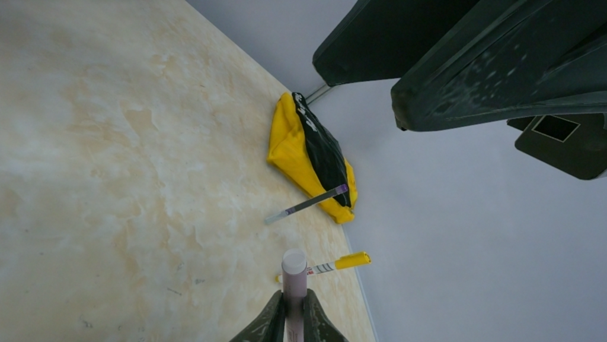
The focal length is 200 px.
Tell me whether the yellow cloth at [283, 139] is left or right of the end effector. left
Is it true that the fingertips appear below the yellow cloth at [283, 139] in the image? yes
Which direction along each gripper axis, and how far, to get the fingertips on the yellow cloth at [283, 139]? left 34 mm; down 18 mm; forward 313 mm
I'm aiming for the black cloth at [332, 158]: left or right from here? right
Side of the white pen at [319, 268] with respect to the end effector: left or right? right
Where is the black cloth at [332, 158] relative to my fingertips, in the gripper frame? right 73 mm; down 84 mm; forward 371 mm
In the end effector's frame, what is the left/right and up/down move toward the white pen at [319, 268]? right 25 mm; down 116 mm
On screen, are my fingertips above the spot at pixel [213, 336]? yes
